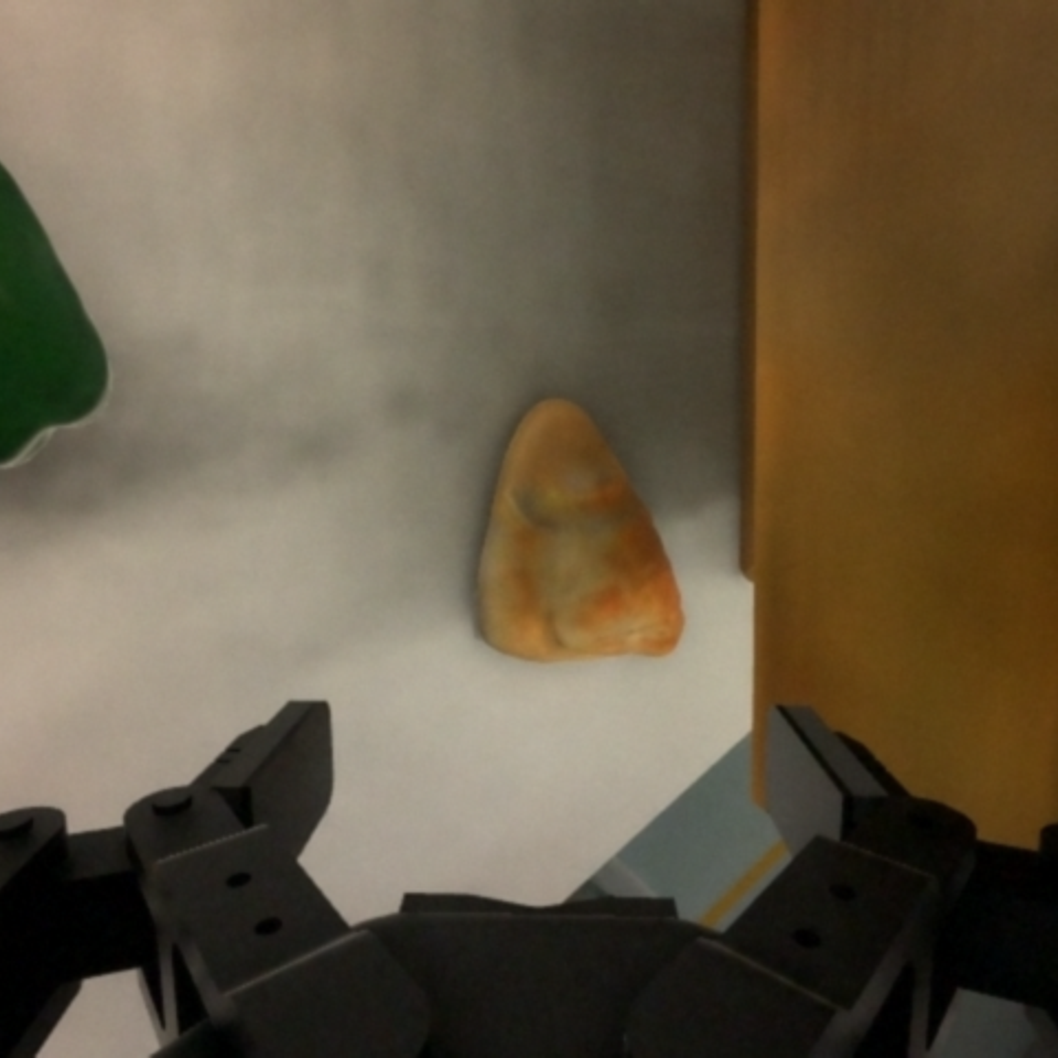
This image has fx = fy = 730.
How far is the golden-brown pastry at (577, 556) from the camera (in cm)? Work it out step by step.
Physical span ≈ 12.2 cm
Edges: (568, 401), (583, 659)
Apparent span = √((583 - 568)² + (659 - 401)²) = 258 px
Distance from the camera = focal length · physical span / apparent span = 730 · 12.2 / 258 = 34.5 cm
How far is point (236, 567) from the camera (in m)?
0.280
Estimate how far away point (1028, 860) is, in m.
0.095
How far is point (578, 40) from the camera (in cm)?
30.3
